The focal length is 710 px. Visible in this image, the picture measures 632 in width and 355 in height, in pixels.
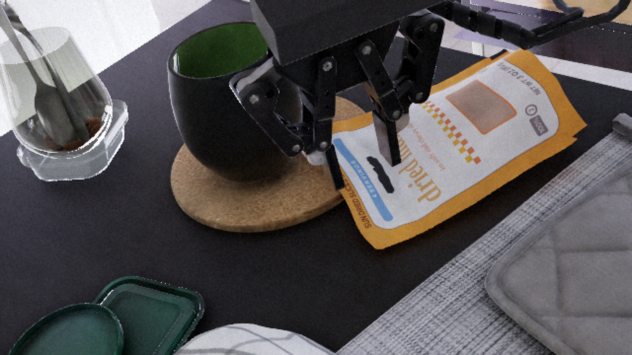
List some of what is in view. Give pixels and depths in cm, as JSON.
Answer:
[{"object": "silver utensil", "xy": [17, 43], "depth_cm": 63.3}]

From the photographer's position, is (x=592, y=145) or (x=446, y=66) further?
(x=446, y=66)

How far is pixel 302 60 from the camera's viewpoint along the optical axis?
1.380 ft

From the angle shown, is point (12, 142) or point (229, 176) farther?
point (12, 142)

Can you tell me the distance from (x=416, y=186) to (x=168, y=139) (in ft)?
0.87

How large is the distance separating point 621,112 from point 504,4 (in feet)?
1.04

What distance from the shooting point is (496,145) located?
0.54 m

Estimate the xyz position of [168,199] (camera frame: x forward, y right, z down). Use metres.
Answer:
(0.612, -0.127, 0.019)

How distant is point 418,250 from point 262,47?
215mm

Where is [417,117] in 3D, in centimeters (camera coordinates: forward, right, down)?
(57.6, 8.2, -4.9)

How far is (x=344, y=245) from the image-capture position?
0.53 meters

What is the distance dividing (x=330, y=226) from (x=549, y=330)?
185mm

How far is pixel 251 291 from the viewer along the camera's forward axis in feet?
1.68

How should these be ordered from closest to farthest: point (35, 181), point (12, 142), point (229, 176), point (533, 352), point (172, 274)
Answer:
point (533, 352), point (172, 274), point (229, 176), point (35, 181), point (12, 142)

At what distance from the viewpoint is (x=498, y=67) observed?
1.869 ft

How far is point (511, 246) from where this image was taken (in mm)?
494

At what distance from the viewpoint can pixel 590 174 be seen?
1.740 ft

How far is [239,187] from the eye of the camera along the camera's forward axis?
23.19 inches
